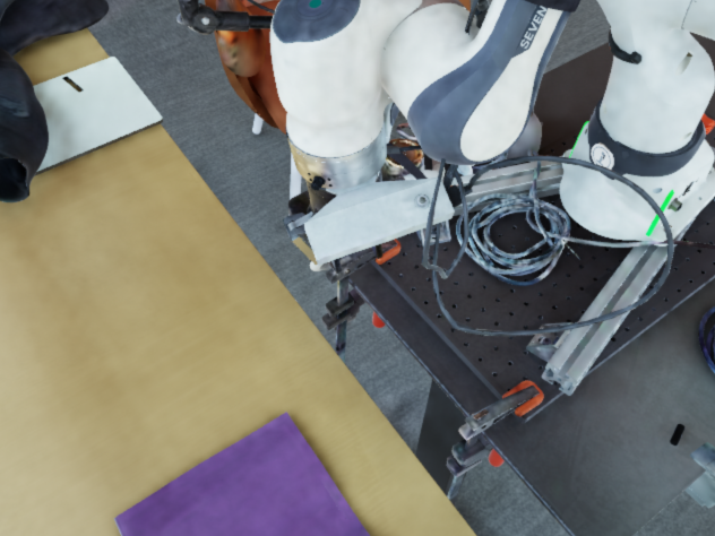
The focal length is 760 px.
<question>Tell me the distance from the viewpoint to the aluminium bar at (563, 360). (Unit: centimetres)</question>
<answer>approx. 85.9 centimeters</answer>
<question>I'd like the distance from the camera to the white board at (92, 111). (Unit: centimetres)</question>
<answer>approx. 130.0 centimeters</answer>
<question>From where this photo was taken, how far away is the grey cable coil at (545, 257) in centimetres?</question>
<answer>approx. 98.5 centimeters</answer>
